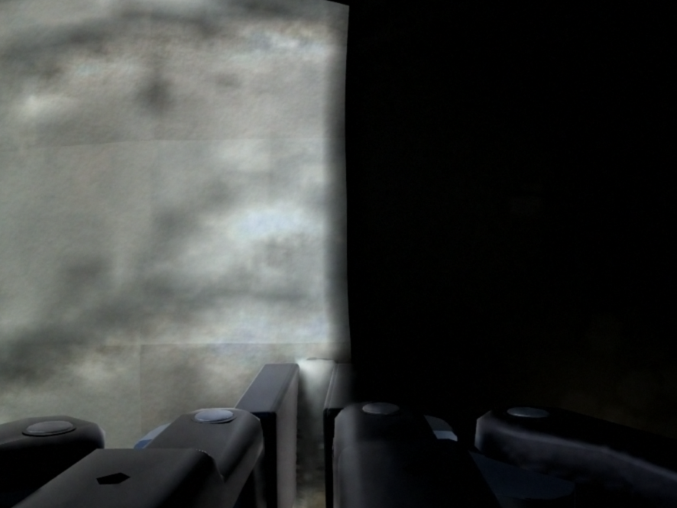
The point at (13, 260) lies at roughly 13.6 centimeters from the camera.
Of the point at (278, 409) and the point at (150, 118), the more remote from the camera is the point at (150, 118).
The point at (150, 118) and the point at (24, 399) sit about 6.7 centimeters from each other.
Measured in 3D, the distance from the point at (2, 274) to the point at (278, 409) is 8.5 centimeters.
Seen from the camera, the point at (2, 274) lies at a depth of 13.6 centimeters.
